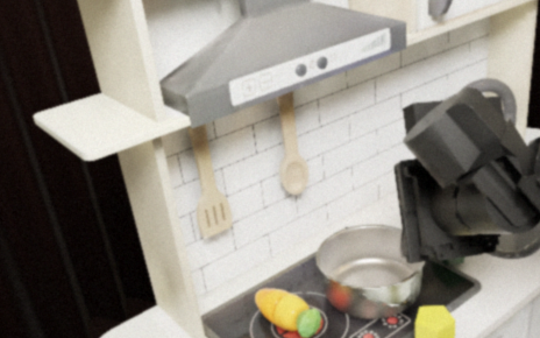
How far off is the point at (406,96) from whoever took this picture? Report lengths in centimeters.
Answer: 86.6
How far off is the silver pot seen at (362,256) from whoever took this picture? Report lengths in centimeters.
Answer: 75.4
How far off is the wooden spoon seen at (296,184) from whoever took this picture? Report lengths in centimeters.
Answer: 75.9
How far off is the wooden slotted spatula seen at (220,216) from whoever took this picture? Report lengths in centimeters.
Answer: 70.2
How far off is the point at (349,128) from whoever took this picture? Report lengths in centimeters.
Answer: 81.7
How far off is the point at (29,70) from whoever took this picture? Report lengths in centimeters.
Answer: 129.4
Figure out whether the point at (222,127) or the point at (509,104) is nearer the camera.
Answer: point at (222,127)
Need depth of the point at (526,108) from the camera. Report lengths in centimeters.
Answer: 93.3
